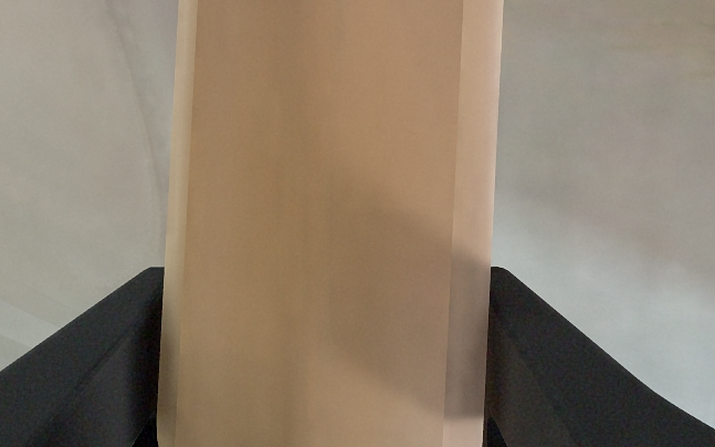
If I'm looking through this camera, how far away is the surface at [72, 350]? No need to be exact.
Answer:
~7 cm
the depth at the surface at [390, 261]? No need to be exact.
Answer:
~7 cm
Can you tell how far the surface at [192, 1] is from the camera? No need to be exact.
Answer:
~8 cm
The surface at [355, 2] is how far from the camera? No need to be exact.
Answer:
~8 cm
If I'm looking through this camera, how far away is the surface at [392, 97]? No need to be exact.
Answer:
~8 cm
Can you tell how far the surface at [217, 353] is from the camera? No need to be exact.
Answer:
~8 cm
